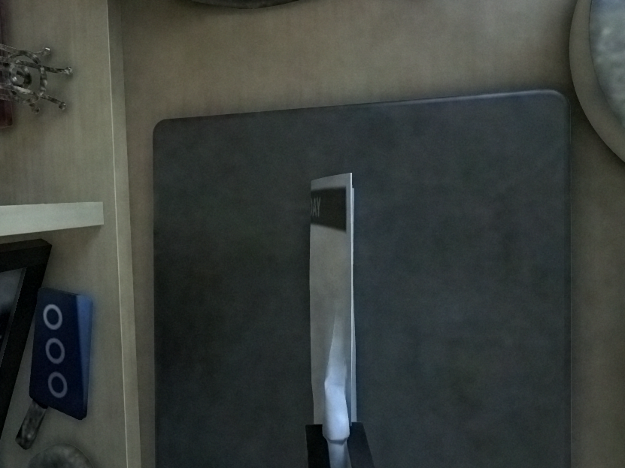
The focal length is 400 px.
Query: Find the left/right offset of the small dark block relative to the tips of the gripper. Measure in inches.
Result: left: 9.1
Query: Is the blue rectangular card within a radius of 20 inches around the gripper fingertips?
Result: yes
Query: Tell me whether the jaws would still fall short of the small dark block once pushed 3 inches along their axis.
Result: yes
